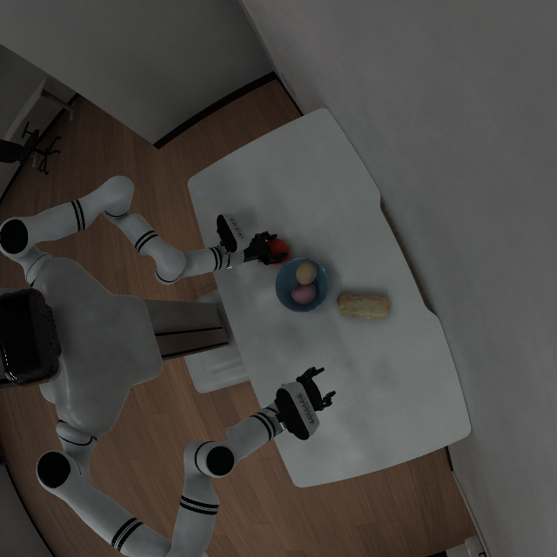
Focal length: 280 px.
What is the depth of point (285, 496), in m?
1.454
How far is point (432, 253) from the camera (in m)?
0.547
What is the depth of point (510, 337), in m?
0.296
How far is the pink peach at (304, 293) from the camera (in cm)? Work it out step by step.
Physical size ≈ 6.7 cm
Endpoints: (291, 293), (315, 293)
Apparent size = 315 - 291 = 24 px
Depth = focal length * physical size / apparent size = 280 * 6.7 / 24 = 78.2 cm
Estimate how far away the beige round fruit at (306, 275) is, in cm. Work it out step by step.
Physical size ≈ 6.3 cm
Endpoints: (306, 261), (306, 284)
Apparent size = 284 - 261 = 23 px
Depth = focal length * physical size / apparent size = 280 * 6.3 / 23 = 76.7 cm
